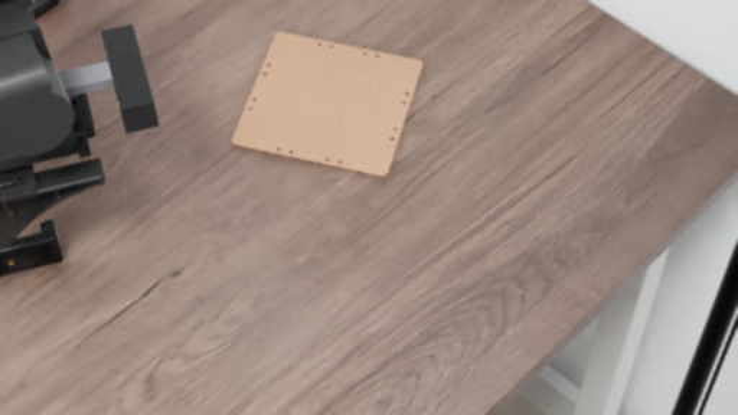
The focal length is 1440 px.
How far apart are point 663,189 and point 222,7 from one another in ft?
1.540

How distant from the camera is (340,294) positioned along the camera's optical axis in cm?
123.1

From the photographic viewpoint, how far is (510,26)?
4.680 feet

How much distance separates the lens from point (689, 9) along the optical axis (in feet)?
4.483

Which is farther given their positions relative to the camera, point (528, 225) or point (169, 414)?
point (528, 225)

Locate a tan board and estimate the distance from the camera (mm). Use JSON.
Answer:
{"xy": [330, 82], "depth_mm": 1373}

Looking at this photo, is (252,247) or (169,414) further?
(252,247)

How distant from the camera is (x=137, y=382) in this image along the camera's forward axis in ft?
3.857

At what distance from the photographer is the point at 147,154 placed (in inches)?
51.97

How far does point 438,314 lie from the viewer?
122.0 cm

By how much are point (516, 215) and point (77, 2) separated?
49.6cm

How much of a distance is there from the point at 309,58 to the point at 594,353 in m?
0.525

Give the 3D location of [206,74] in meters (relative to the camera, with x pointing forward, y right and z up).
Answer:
(1.381, -0.155, 0.128)

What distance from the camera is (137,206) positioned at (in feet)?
4.213

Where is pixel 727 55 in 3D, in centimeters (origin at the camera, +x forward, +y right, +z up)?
(136.8, 34.0, 14.4)

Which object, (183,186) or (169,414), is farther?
(183,186)

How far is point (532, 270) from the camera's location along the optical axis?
49.20 inches

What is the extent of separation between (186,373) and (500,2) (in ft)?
1.696
